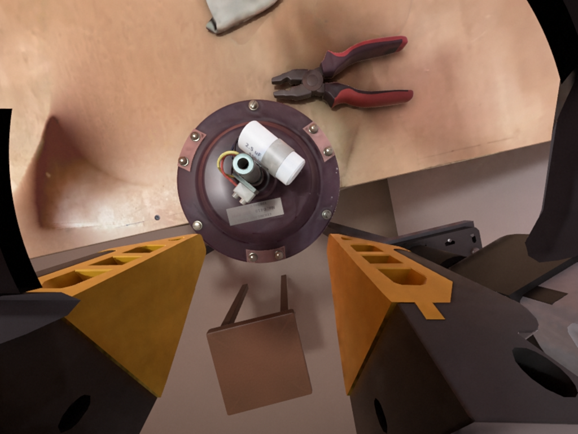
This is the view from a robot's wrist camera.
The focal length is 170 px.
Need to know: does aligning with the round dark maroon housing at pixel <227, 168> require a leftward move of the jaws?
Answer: yep
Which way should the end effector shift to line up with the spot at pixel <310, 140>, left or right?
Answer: right
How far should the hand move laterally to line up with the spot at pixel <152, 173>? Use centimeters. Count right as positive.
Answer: -17.6
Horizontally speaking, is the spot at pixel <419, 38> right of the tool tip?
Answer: yep
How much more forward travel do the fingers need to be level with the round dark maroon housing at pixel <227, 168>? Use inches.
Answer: 3.6
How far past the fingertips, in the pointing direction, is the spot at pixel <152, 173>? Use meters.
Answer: 0.153
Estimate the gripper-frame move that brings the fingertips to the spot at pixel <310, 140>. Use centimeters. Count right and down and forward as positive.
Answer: (3.7, -3.9, 12.8)
